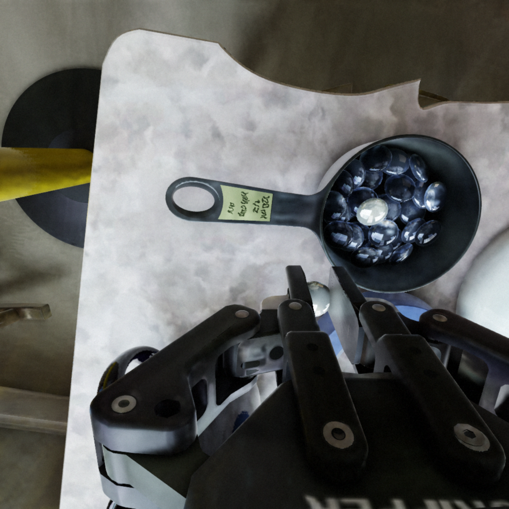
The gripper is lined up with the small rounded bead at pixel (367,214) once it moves 0.036 m right and 0.023 m up.
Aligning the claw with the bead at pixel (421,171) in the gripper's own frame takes 0.067 m right and 0.045 m up.
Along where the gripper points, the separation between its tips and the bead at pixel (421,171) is 0.053 m.
